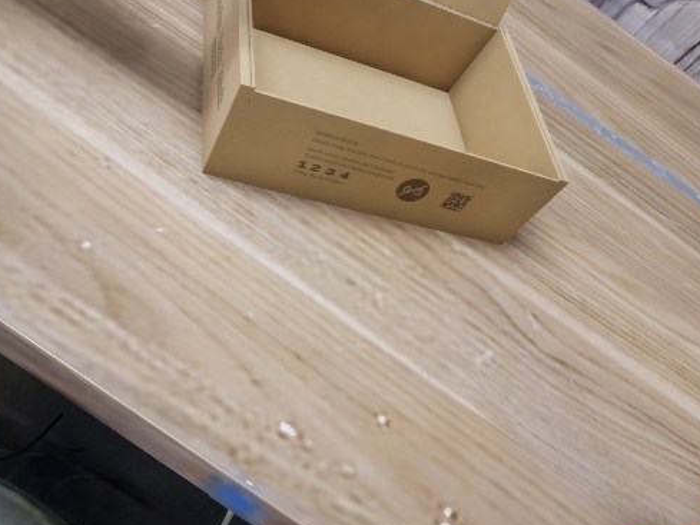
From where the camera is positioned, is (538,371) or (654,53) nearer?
(538,371)

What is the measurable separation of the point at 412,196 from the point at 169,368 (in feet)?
0.599

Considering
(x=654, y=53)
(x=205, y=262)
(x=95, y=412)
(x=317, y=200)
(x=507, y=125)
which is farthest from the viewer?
(x=654, y=53)

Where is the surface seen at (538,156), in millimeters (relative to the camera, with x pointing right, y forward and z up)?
(118, 450, 66)

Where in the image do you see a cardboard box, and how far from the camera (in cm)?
(276, 102), 35.3 cm

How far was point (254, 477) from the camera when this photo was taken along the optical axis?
30.3 cm

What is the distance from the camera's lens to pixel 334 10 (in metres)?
0.482

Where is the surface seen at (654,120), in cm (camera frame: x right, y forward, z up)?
(30.2, 71.7, 14.1)

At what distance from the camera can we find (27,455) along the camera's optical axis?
1072 mm

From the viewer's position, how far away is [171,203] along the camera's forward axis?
1.200 ft

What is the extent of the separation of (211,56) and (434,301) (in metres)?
0.196

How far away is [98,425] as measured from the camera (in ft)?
3.788

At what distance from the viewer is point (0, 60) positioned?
1.202ft

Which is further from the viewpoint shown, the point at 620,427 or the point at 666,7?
the point at 666,7

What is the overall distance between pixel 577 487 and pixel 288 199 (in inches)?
8.71

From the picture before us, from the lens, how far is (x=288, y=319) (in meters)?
0.359

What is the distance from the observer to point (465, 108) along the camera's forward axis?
0.530m

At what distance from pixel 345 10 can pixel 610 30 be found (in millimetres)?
447
